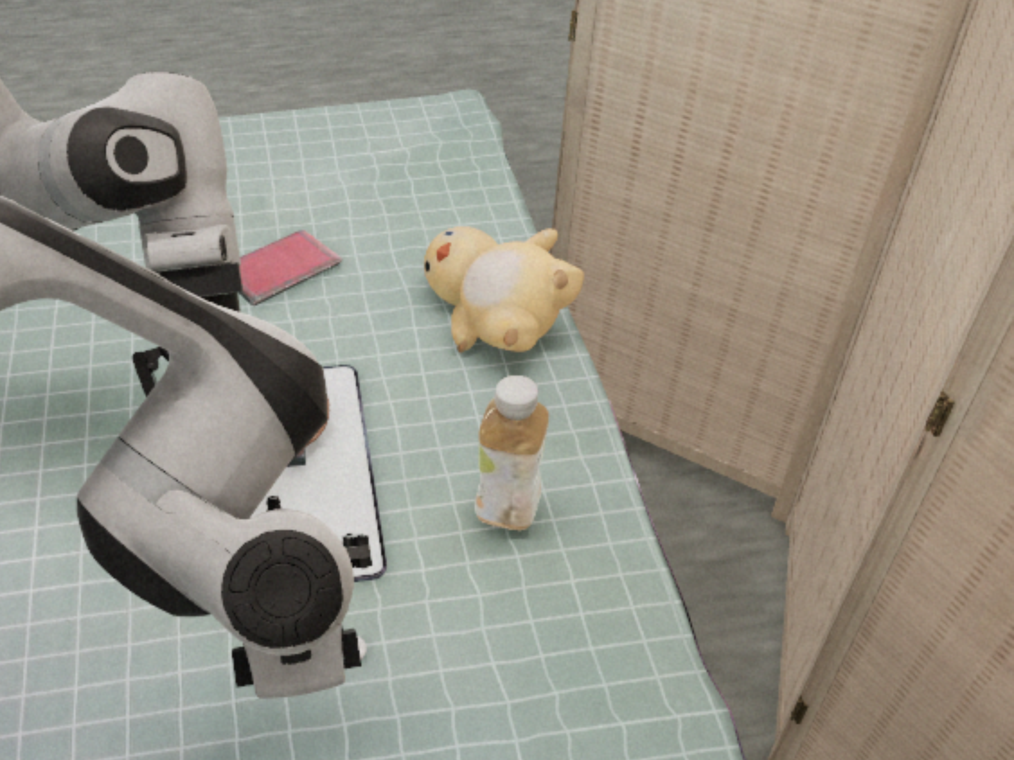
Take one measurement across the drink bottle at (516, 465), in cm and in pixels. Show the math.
Real size ~ 5.8 cm
Edge pixels: (478, 462), (539, 467)
Apparent size = sqrt((539 - 478)**2 + (467 - 462)**2) = 61 px
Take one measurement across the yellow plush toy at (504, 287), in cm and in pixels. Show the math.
Real size ~ 12.1 cm
Edge pixels: (504, 242), (504, 348)
Apparent size = 348 - 242 = 106 px
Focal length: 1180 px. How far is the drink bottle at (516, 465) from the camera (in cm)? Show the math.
Depth = focal length * real size / apparent size = 1180 * 5.8 / 61 = 112.2 cm
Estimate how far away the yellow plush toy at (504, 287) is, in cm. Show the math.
Depth = focal length * real size / apparent size = 1180 * 12.1 / 106 = 134.7 cm
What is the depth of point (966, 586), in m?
1.269
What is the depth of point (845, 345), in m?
1.791
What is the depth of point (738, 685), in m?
1.898
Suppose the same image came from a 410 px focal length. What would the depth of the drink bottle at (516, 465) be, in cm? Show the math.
Depth = focal length * real size / apparent size = 410 * 5.8 / 61 = 39.0 cm
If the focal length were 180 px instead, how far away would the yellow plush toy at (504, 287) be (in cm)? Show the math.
Depth = focal length * real size / apparent size = 180 * 12.1 / 106 = 20.5 cm
